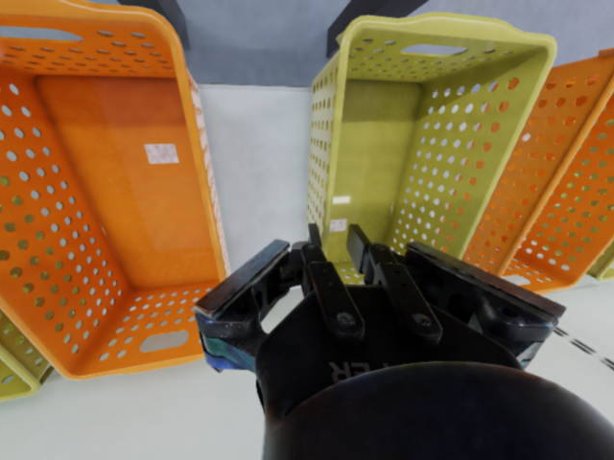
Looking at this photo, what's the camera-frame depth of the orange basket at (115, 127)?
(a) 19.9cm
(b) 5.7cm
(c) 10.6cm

(a)

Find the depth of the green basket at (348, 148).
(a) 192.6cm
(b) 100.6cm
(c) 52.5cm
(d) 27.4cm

(d)

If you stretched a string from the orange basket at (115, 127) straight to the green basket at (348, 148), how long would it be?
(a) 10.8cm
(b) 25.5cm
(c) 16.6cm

(b)

